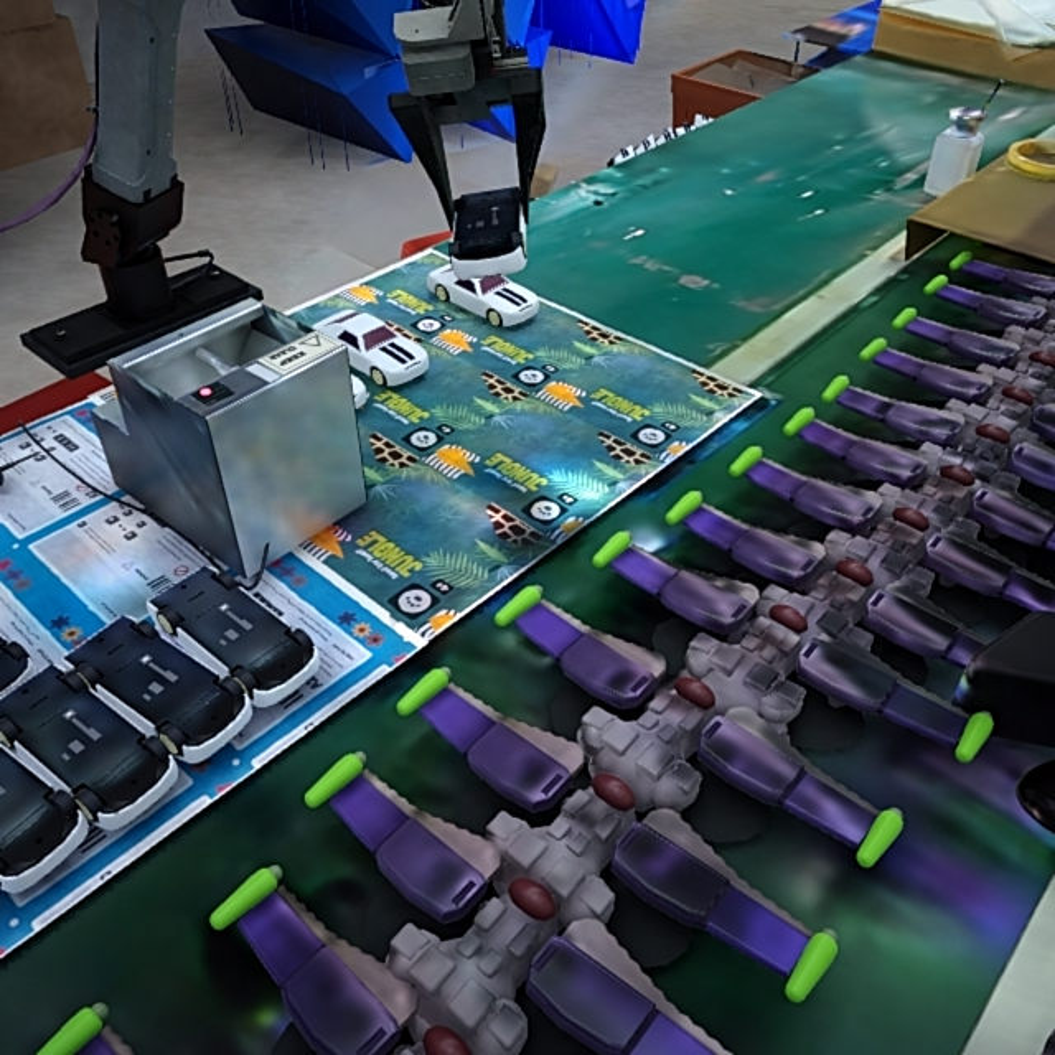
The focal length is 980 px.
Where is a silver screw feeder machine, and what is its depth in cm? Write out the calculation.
Location: (276, 398)
Edge pixels: (190, 325), (290, 550)
Size in pixels = √((290 − 190)² + (550 − 325)²) = 246 px
Real size ≈ 17.9 cm
Distance = focal length × real size ÷ size in pixels = 980 × 17.9 ÷ 246 = 71.3 cm
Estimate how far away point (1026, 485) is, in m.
0.819
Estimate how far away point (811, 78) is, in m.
1.676
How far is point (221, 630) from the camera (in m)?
0.643
